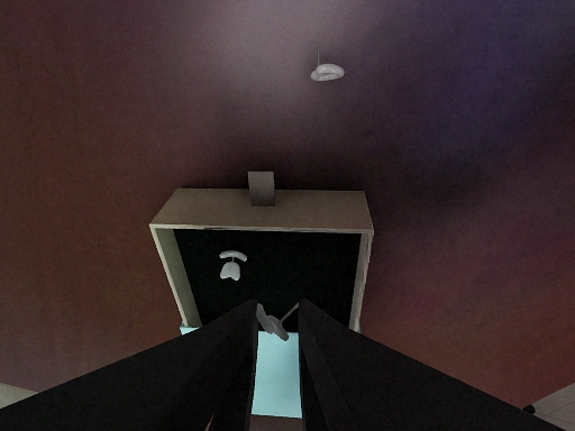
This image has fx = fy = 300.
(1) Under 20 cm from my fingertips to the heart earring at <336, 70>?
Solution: Yes
